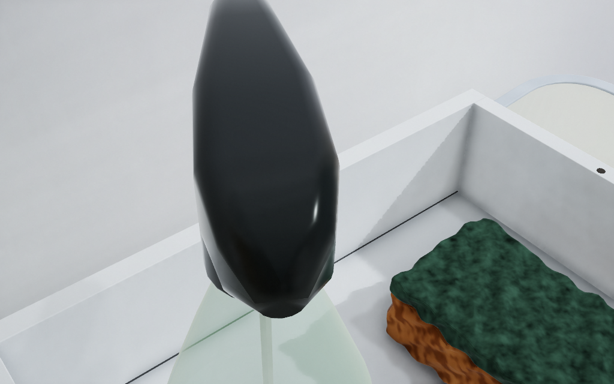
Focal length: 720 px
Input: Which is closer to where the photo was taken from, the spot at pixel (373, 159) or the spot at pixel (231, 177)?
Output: Pretty sure it's the spot at pixel (231, 177).
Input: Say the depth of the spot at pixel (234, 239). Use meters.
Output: Its depth is about 0.13m.
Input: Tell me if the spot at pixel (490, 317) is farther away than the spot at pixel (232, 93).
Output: Yes.
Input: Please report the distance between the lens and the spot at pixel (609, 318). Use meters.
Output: Its depth is about 0.32m.
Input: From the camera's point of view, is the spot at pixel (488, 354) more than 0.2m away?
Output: Yes.
